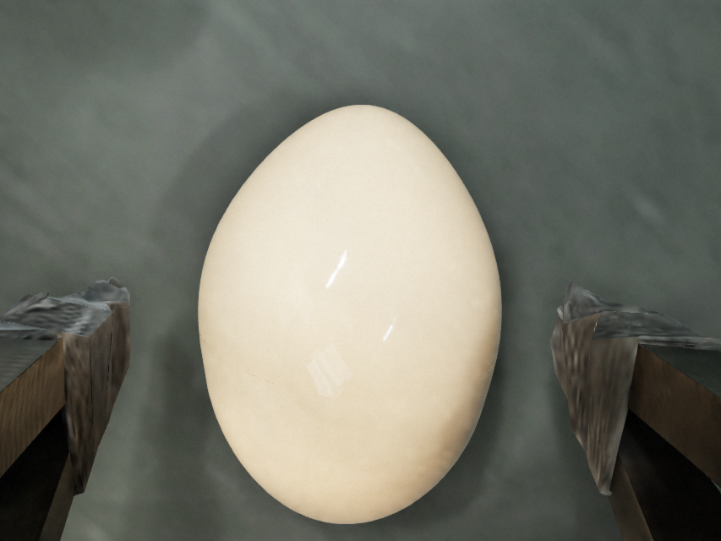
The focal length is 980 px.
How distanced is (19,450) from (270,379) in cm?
3.4

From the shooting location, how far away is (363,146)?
12.8 centimetres

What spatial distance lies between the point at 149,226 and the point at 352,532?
0.067m

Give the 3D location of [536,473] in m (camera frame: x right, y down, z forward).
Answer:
(0.032, 0.037, 0.180)

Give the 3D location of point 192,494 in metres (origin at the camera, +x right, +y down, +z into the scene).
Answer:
(-0.030, 0.040, 0.176)

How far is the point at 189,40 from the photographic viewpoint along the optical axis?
0.515 feet

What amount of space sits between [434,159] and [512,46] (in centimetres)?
3.9

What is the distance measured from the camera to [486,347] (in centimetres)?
13.3

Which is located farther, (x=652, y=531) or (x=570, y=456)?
(x=570, y=456)

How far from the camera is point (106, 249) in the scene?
164 mm

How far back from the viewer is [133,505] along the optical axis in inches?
6.90

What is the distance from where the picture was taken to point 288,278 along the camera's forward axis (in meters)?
0.124

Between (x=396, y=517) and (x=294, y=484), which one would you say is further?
(x=396, y=517)

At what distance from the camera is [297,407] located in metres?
0.126

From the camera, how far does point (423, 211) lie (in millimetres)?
127

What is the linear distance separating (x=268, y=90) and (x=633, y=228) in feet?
0.221

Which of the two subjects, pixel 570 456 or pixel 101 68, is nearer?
pixel 101 68

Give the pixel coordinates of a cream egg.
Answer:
[368,297]
